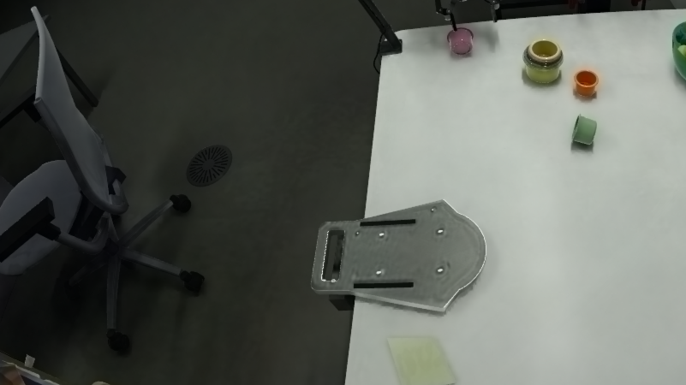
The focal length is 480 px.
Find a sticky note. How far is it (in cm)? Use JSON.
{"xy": [414, 372], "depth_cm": 63.0}
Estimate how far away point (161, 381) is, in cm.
132.0
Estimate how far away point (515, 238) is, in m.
0.73
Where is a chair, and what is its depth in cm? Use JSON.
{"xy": [44, 216], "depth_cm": 103.9}
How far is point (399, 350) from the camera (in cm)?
65.8
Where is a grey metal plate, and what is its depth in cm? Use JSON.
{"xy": [450, 248], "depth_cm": 73.0}
